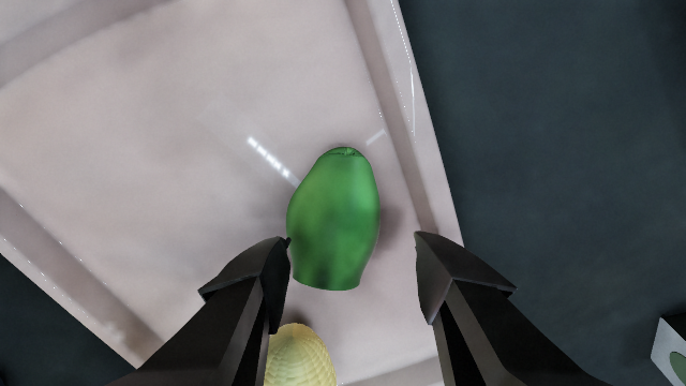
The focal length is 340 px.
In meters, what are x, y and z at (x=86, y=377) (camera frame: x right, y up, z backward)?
(-0.132, -0.095, -0.177)

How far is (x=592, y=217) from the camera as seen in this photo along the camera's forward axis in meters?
0.138

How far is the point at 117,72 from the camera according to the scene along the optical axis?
9.9cm

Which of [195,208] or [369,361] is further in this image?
[369,361]

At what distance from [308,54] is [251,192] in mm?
51

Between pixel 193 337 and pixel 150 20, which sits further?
pixel 150 20

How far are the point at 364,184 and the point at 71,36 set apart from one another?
91 mm

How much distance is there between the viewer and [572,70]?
10.7 cm

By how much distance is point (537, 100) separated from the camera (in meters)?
0.112

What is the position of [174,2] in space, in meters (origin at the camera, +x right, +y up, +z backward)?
(-0.044, 0.050, -0.091)

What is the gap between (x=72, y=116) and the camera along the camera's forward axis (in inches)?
4.13

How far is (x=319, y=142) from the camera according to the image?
11.3cm

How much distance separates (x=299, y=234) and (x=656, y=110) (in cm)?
12.7

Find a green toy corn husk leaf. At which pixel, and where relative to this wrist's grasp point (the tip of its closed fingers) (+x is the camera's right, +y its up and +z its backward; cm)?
[326,252], offset (-0.9, -0.5, 0.0)

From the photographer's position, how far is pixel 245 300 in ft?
0.271

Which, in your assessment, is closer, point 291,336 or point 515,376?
point 515,376

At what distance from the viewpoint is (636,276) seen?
0.156 meters

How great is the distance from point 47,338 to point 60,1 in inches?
6.09
